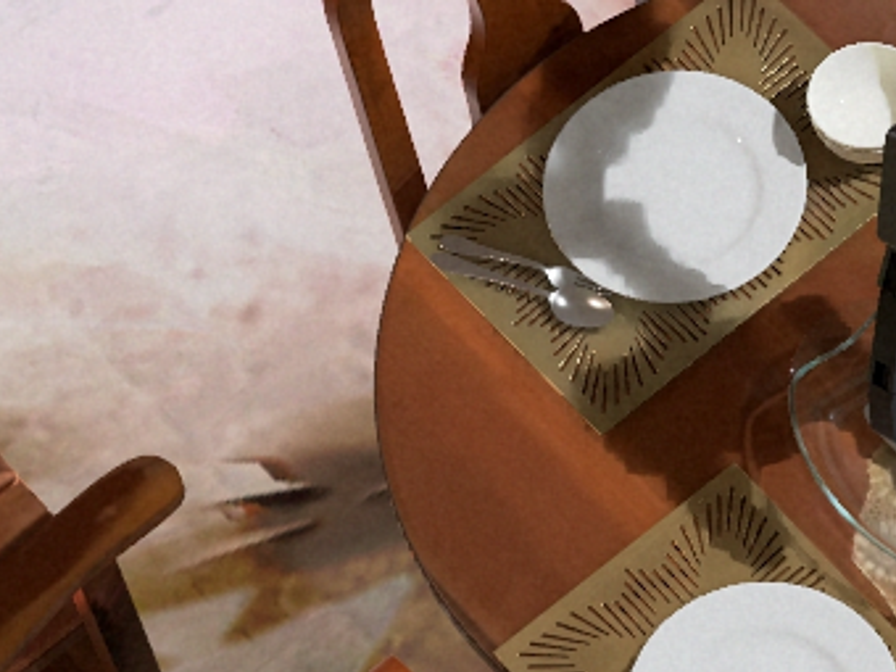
Input: Check whether the width of the white plate @ (x=689, y=175) is under 1 ft.
Output: yep
Input: Guess how far the white plate @ (x=689, y=175) is from the lens.
Output: about 15.4 ft
